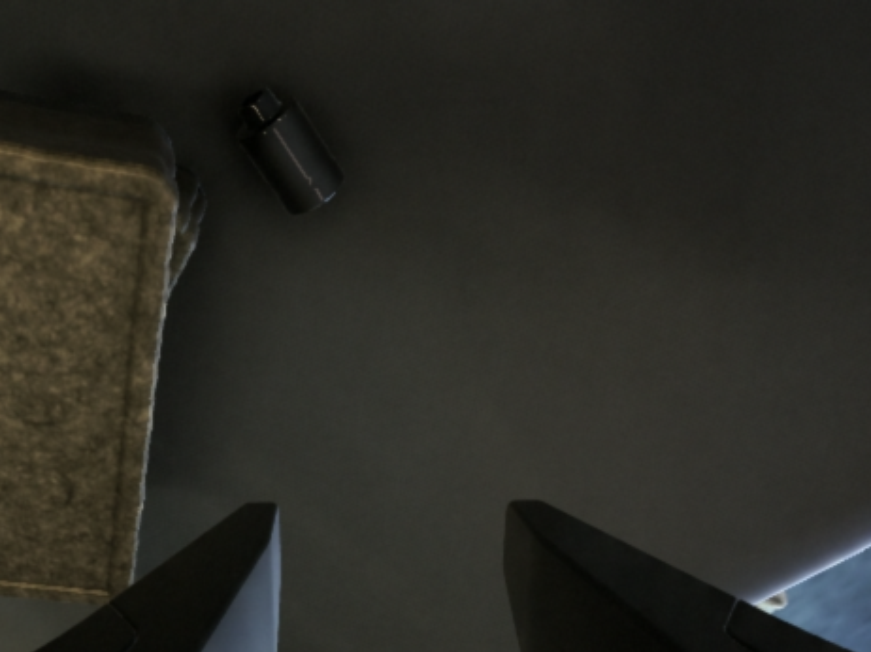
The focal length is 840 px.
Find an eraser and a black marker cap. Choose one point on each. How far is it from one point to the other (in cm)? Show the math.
Eraser: at (46, 357), depth ~ 18.5 cm
Black marker cap: at (291, 166), depth ~ 20.8 cm
Gap in the image plane ~ 7.1 cm
Depth gap = 20.8 - 18.5 = 2.3 cm
Total distance = sqrt(gap in the image plane**2 + depth gap**2) = sqrt(7.1**2 + 2.3**2) = 7.5 cm
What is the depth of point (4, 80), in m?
0.21
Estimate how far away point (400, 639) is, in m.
0.32
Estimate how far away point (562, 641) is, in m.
0.09
